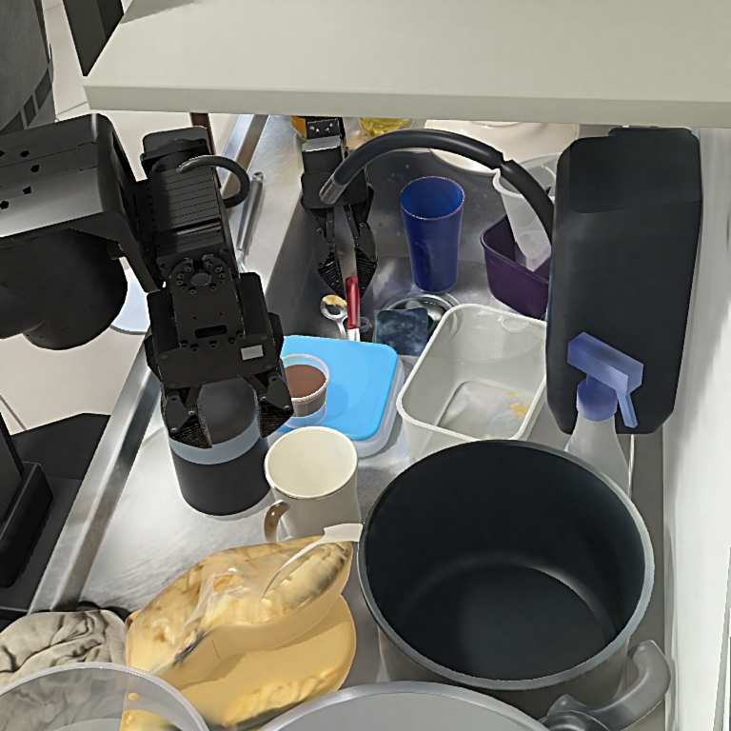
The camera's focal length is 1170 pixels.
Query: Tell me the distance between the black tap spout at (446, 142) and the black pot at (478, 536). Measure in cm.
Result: 38.6
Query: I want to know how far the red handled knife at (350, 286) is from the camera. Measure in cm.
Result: 151.6
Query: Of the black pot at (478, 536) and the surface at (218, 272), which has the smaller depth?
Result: surface at (218, 272)
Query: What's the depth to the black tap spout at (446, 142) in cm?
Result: 115.6
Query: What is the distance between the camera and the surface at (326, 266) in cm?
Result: 148.8
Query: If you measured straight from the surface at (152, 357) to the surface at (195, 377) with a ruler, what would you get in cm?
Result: 3.3
